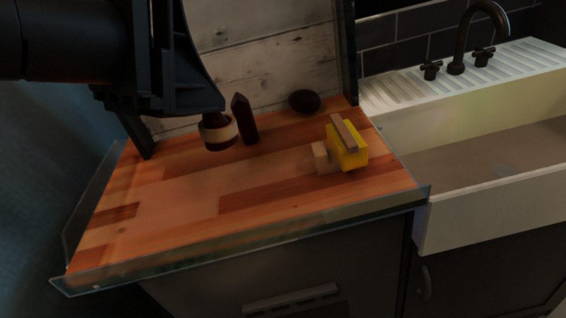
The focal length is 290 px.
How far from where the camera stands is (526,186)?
30.2cm

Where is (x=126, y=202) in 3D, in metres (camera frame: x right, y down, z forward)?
(-0.208, 0.058, 0.387)

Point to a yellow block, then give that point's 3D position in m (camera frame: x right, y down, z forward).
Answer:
(362, 156), at (0.087, -0.003, 0.318)

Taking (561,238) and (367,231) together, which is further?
(561,238)

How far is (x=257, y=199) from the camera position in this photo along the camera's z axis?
34.4 cm

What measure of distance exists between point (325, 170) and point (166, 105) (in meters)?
0.198

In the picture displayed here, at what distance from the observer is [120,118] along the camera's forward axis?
413 mm

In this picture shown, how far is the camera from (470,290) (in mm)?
498

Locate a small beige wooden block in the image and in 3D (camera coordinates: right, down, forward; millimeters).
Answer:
(322, 165), at (47, 8, 343)

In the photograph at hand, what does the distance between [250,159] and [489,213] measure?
0.961 feet

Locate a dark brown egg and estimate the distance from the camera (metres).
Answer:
(300, 100), 0.437 metres

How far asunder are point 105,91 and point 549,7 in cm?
64.4

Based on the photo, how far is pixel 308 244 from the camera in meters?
0.345

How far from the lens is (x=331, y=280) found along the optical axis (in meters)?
0.405

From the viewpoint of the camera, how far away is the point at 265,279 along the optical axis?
0.378m

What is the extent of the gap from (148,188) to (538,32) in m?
0.678

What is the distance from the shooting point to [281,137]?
0.430 m

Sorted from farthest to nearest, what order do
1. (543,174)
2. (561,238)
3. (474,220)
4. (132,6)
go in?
(561,238)
(474,220)
(543,174)
(132,6)

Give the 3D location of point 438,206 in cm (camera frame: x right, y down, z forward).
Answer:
(16.1, 4.9, 30.0)

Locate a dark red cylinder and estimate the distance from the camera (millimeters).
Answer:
[248, 133], 416 millimeters

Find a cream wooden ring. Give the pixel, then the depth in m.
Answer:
(208, 136), 0.299 m
